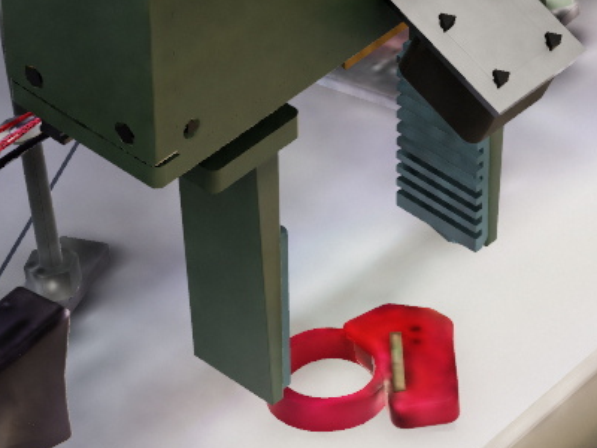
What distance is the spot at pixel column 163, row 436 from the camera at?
1010 mm.
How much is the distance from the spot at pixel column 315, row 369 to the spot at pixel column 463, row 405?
37 mm.
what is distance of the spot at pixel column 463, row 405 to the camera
1007 mm.
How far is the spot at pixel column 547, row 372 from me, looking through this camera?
1013 mm.
